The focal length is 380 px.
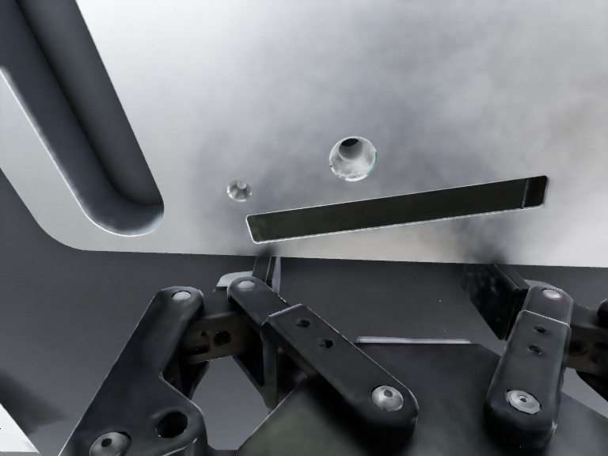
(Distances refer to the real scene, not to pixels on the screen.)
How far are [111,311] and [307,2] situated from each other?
0.543 feet

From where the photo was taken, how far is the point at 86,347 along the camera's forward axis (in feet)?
0.668

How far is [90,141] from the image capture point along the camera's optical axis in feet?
0.450

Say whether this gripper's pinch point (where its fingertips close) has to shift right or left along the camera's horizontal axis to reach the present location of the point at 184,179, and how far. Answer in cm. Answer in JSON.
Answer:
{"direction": "left", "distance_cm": 6.7}

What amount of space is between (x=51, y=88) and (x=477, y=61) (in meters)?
0.129

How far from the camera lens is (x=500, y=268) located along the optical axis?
13.6 cm

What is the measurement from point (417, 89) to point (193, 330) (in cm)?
9.2

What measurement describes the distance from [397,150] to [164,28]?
2.83 inches

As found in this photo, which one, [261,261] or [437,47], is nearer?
[437,47]

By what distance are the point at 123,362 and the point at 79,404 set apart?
197 millimetres

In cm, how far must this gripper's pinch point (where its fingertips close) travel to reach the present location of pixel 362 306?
3.0

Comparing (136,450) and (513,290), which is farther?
(513,290)

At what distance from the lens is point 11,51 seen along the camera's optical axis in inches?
4.26

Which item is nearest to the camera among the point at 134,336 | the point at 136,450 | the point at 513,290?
the point at 136,450

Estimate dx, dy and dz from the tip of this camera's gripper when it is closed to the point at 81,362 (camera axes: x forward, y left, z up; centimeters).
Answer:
(4.0, 15.3, -6.5)

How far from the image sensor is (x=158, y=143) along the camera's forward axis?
0.115 meters

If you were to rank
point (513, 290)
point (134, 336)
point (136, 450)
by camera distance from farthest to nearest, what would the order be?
point (513, 290) → point (134, 336) → point (136, 450)

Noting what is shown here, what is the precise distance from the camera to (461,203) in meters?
0.124

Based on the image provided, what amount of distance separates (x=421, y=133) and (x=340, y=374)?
0.072 meters

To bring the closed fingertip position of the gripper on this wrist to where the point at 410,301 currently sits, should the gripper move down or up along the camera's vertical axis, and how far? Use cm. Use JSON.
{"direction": "down", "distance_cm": 2.5}

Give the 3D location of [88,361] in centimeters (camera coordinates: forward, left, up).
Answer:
(21.0, 12.0, -7.4)

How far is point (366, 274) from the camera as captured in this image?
0.169 metres

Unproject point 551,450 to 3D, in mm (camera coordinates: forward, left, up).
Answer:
(68, -45, -40)

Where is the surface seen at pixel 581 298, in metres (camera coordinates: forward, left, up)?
(0.174, -0.128, -0.033)

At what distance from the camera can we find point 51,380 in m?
0.221

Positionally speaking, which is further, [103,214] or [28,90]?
[103,214]

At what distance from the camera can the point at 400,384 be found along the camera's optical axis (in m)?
0.074
